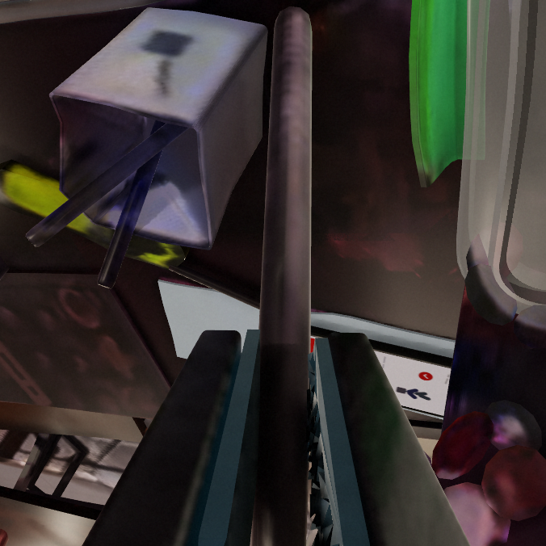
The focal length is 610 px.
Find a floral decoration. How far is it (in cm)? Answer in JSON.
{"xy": [506, 485], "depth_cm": 22.1}
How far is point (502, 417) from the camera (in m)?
0.240
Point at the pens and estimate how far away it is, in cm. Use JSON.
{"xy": [67, 214], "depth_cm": 29.3}
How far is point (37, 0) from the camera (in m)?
0.340
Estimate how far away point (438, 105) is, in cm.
21.5
